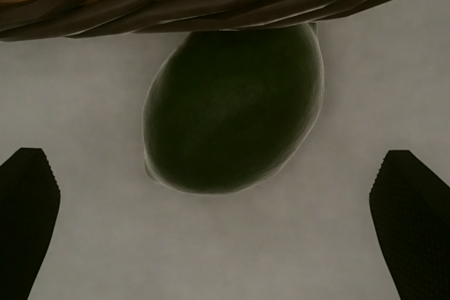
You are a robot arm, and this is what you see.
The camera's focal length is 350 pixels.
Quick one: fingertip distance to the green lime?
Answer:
roughly 22 millimeters
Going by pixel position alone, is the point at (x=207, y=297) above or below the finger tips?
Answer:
below
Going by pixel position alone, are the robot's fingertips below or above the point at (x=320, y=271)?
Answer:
above
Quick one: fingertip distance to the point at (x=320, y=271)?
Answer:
roughly 101 millimeters
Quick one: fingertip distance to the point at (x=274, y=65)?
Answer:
roughly 33 millimeters
